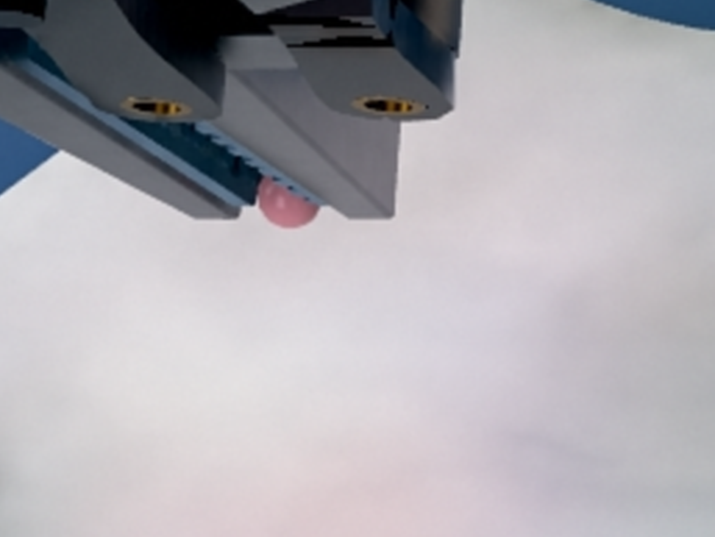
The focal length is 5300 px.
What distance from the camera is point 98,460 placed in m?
0.51

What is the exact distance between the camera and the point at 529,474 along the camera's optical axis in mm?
498

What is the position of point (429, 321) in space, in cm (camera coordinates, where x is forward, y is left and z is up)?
(52.1, -0.7, -0.5)

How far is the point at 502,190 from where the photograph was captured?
53.6 centimetres

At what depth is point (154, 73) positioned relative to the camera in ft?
1.40

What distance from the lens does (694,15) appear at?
1.826 ft

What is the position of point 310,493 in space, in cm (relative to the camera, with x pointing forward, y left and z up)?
(50.2, 0.4, -2.1)

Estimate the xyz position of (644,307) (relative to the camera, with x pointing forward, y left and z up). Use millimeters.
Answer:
(515, -28, -4)

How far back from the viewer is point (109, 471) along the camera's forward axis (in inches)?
20.17

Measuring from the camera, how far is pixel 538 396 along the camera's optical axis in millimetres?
507

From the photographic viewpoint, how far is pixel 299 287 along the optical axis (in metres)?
0.53

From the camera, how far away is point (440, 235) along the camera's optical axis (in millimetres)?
531
